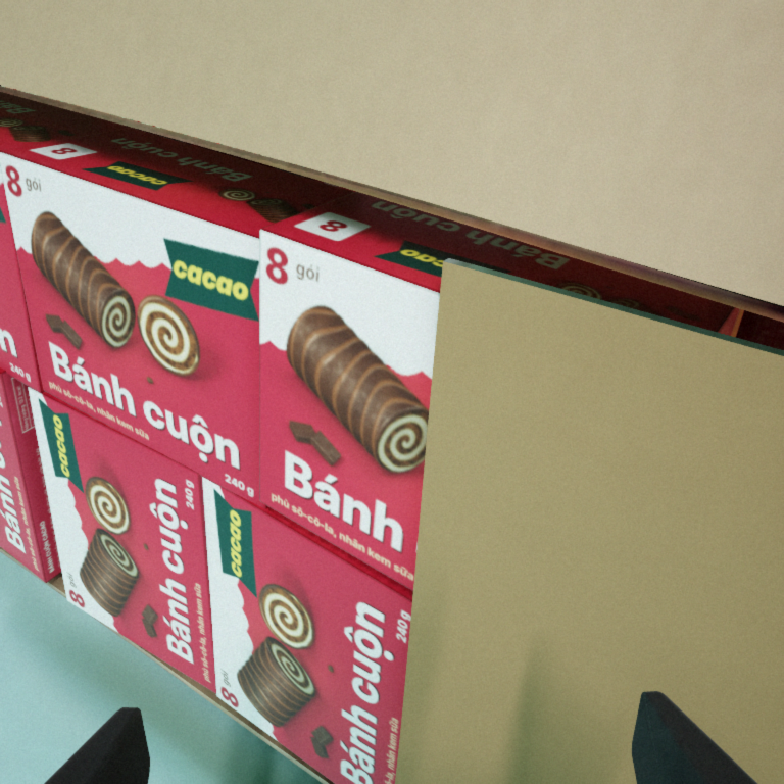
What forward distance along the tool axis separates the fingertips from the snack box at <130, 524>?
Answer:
Around 17.9 centimetres.
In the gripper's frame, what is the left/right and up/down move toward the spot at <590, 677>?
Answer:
Right 5.3 centimetres, down 5.9 centimetres.
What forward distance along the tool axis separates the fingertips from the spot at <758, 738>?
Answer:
Around 4.3 centimetres.
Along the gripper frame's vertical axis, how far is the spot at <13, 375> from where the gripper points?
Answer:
Down 4.3 centimetres.
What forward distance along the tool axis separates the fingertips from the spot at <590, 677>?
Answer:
Around 6.6 centimetres.
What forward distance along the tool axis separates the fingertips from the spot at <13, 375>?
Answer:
Around 21.4 centimetres.
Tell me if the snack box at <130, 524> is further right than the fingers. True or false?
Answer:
False.
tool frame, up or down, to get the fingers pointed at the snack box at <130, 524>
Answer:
Down.
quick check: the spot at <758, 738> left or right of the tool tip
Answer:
Right.
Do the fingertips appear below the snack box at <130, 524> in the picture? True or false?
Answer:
True.
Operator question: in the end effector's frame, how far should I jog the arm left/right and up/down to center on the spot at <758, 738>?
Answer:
Right 8.8 centimetres, down 5.5 centimetres.
